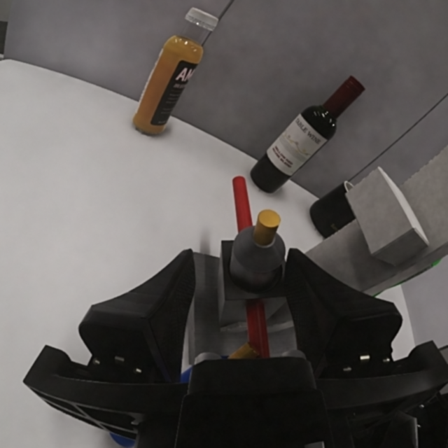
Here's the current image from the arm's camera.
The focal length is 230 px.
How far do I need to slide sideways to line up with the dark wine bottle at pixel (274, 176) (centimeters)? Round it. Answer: right by 6cm
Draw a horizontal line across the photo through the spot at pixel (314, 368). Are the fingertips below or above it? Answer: above
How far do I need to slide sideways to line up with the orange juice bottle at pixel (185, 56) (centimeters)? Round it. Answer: left by 6cm
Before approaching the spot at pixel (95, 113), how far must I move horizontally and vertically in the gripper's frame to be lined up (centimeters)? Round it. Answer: left by 21cm and up by 11cm
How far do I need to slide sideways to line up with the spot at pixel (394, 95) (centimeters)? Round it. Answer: right by 29cm
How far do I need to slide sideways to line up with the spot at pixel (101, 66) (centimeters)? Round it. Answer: left by 23cm
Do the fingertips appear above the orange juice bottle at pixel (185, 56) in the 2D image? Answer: no
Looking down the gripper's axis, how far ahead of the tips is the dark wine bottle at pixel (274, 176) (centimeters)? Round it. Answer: 25cm
